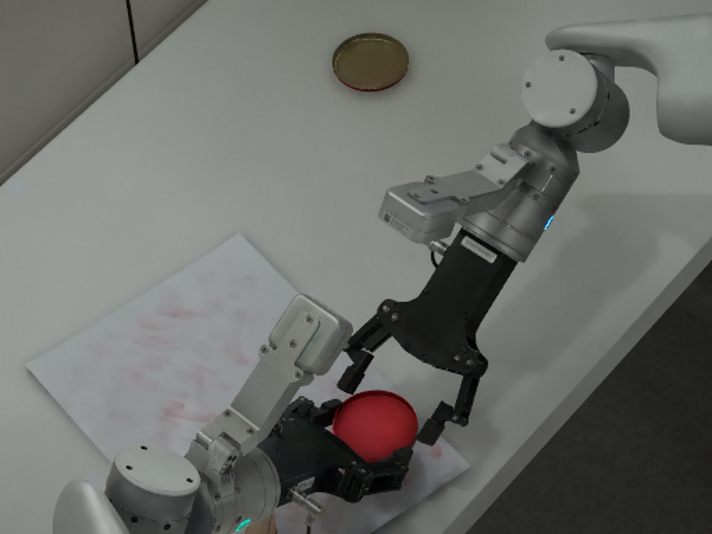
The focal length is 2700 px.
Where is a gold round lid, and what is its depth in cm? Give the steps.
Pixel: (371, 71)
Edge pixels: (332, 61), (408, 61)
Size in the image = 408 - 332 = 76 px
Actual size ≈ 6.5 cm
Depth = focal length · actual size / size in the image = 2700 · 6.5 / 76 = 230.9 cm
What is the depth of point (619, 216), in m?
2.20
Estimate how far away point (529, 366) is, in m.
2.11
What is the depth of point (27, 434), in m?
2.08
